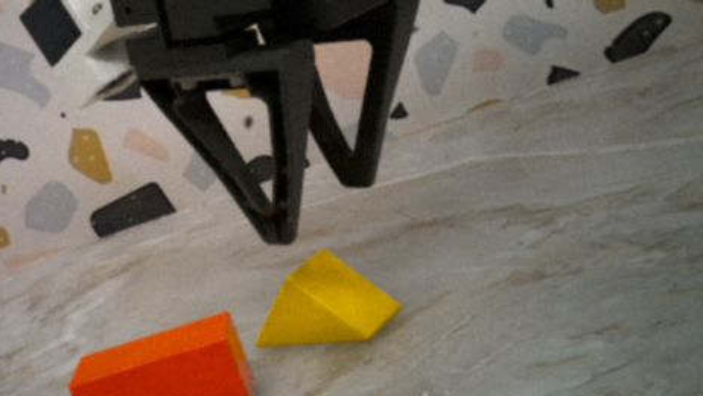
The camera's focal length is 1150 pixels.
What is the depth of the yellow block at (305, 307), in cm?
43.9
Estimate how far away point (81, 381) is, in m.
0.400
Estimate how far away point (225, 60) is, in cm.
36.6
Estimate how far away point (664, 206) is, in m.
0.450
